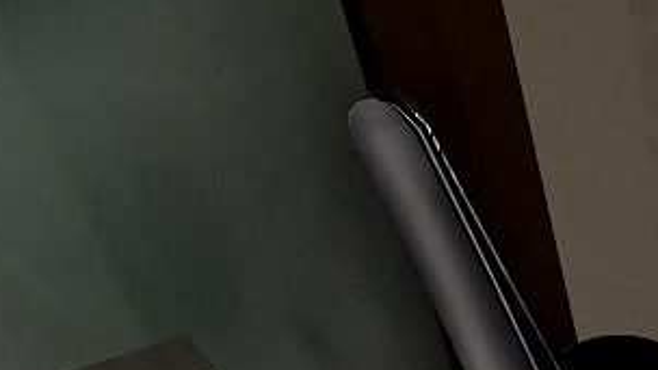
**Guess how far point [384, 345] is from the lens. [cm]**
11

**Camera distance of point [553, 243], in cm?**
11

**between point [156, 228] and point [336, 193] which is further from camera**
point [156, 228]

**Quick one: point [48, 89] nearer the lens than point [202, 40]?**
no

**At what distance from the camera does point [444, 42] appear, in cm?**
10

